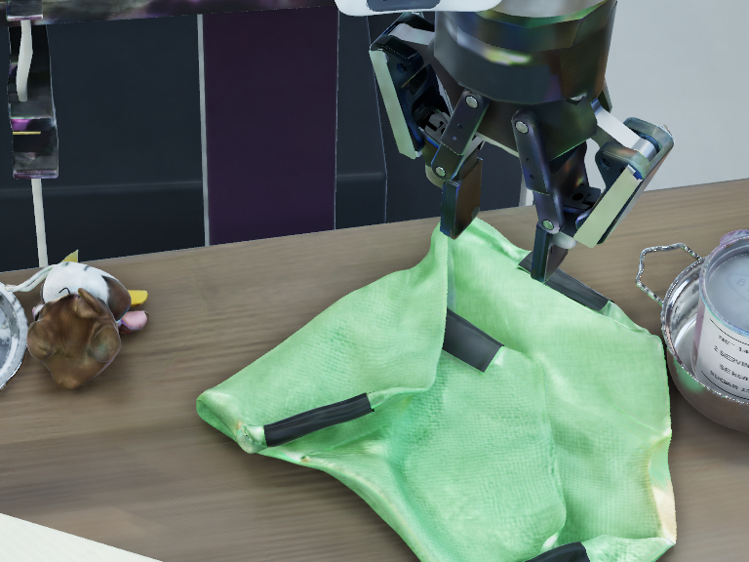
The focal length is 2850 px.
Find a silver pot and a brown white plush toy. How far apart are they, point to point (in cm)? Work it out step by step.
Silver pot: at (677, 297), depth ~ 135.7 cm
Brown white plush toy: at (75, 336), depth ~ 132.8 cm
Gap in the image plane ~ 28.4 cm
Depth gap = 135.7 - 132.8 = 2.9 cm
Distance = sqrt(gap in the image plane**2 + depth gap**2) = sqrt(28.4**2 + 2.9**2) = 28.5 cm
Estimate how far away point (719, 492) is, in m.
1.31
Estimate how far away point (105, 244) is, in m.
2.08
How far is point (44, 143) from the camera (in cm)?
146.1
